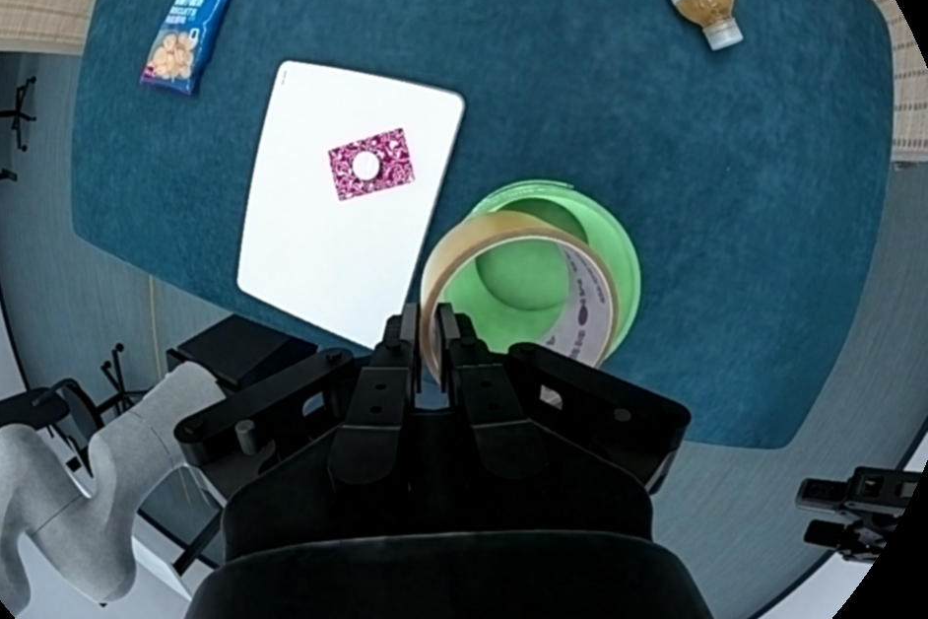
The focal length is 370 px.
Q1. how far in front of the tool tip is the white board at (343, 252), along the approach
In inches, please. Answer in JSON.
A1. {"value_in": 9.7}

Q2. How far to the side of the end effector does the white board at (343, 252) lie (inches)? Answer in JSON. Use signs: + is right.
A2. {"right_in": -3.4}

